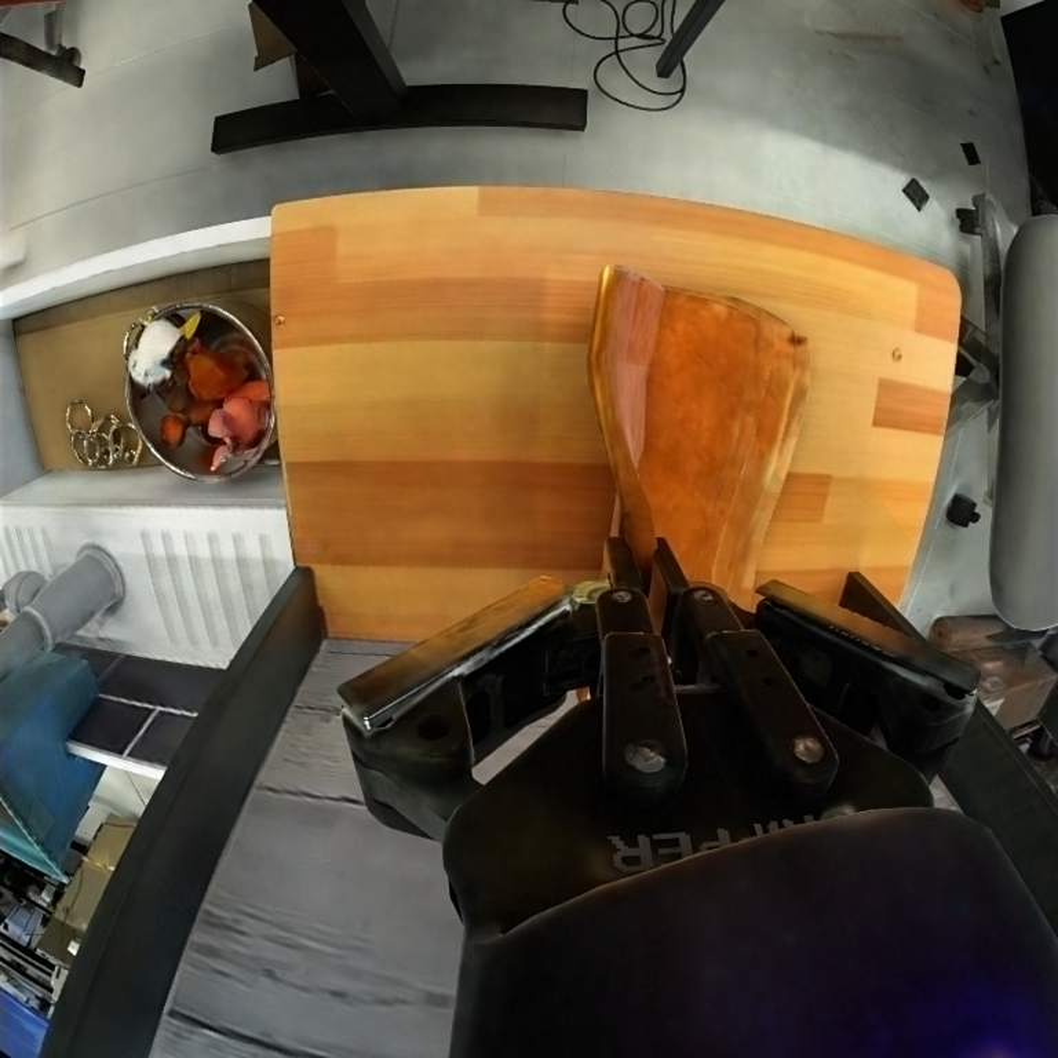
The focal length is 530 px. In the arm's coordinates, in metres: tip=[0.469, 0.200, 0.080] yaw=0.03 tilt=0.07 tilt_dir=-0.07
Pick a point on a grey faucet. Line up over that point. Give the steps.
Grey faucet: at (92, 573)
Going straight down, the gripper lands at: (589, 470)
Gap right in the image ≈ -0.315 m
Gap up in the image ≈ -0.054 m
Image right, in the arm's axes = (cos(yaw), sin(yaw)) = (cos(0.03), sin(0.03)) = (1.000, 0.030)
Image up, in the arm's axes = (-sin(yaw), cos(yaw)) = (-0.030, 1.000)
Move = gap right * image right + gap up * image up = -0.315 * (1.000, 0.030) + (-0.054) * (-0.030, 1.000) = (-0.313, -0.063) m
Goal = tip + move = (0.469, 0.200) + (-0.313, -0.063) = (0.156, 0.137) m
Length of the move = sqrt((-0.313)^2 + (-0.063)^2) = 0.319 m
Already lined up (within 0.02 m)? 0.319 >= 0.02, so no
